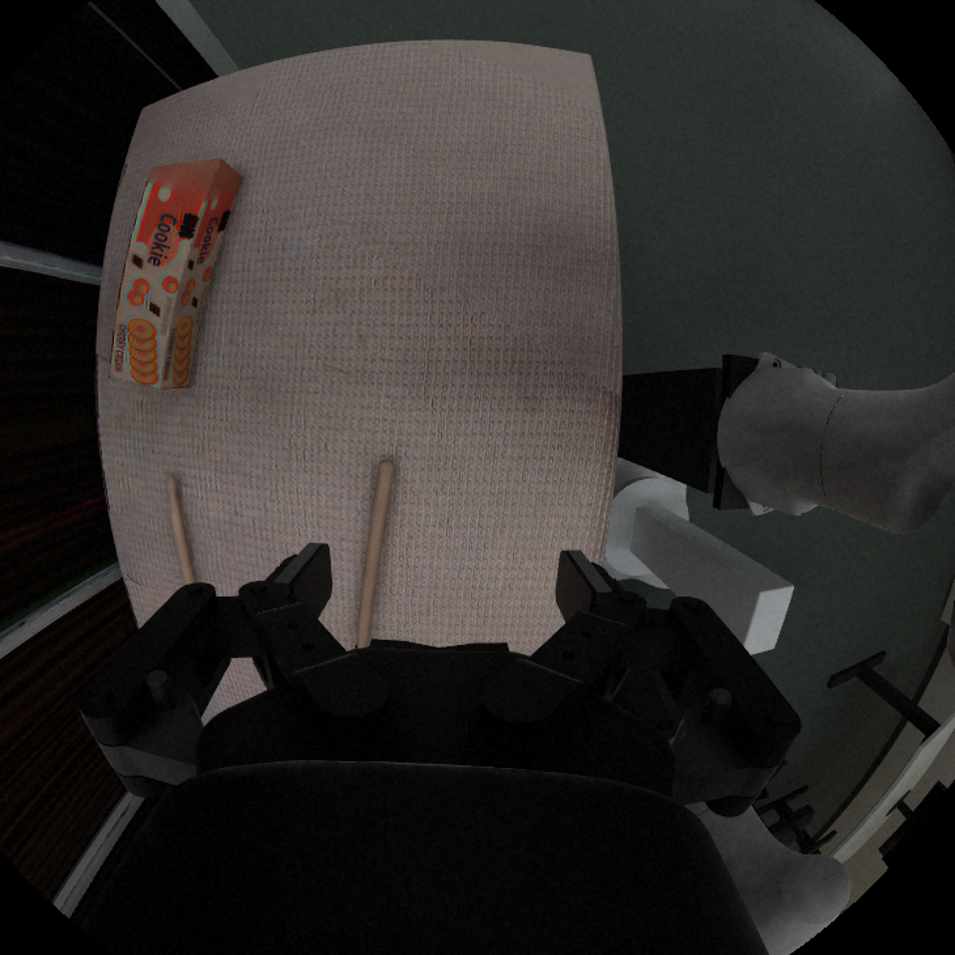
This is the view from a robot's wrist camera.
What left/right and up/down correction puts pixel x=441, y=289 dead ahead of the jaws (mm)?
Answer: 7 mm to the left and 164 mm up
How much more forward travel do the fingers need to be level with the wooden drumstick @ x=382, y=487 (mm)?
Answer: 224 mm
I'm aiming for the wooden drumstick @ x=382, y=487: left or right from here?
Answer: left
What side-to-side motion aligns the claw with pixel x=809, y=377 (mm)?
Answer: 343 mm to the right
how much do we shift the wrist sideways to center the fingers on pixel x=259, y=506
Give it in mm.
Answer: 201 mm to the left
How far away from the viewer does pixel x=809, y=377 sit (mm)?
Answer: 277 mm
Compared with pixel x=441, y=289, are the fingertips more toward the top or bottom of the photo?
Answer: bottom
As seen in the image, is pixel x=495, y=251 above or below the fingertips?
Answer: above
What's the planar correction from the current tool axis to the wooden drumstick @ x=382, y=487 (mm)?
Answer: 62 mm to the left and 21 mm down
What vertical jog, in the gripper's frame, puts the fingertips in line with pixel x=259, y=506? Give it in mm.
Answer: 48 mm down
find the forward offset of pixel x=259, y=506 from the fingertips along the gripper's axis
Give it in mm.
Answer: 240 mm
